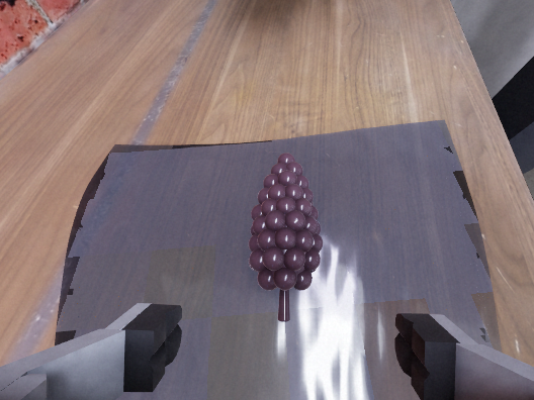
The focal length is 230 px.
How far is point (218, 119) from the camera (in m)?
0.313
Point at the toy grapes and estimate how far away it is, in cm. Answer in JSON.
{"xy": [293, 241], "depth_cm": 17.0}
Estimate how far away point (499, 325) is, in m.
0.195
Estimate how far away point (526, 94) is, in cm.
51.3
